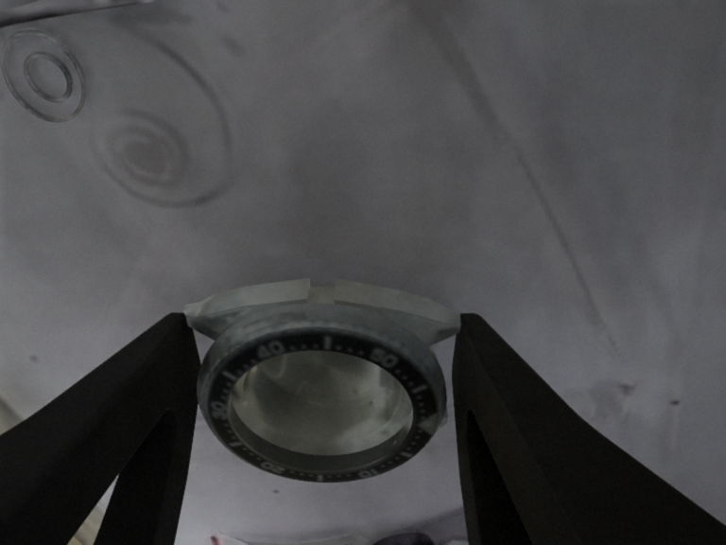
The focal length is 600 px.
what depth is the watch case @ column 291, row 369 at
0.102 metres
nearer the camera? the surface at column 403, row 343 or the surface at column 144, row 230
the surface at column 403, row 343
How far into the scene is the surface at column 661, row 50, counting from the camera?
0.094 metres
